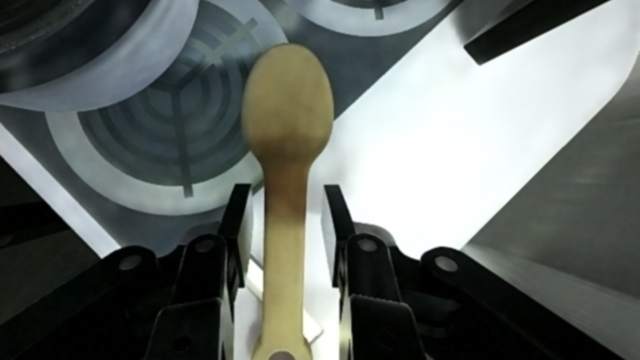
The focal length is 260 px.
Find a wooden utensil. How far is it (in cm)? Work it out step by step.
Position in the image: (304, 118)
Edges: (287, 43), (287, 352)
Apparent span = 352 − 43 = 309 px
Actual span ≈ 13.9 cm
Depth = focal length × actual span / apparent span = 260 × 13.9 / 309 = 11.7 cm
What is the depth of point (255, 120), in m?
0.117
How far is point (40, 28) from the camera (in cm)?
6.1
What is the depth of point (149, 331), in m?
0.070
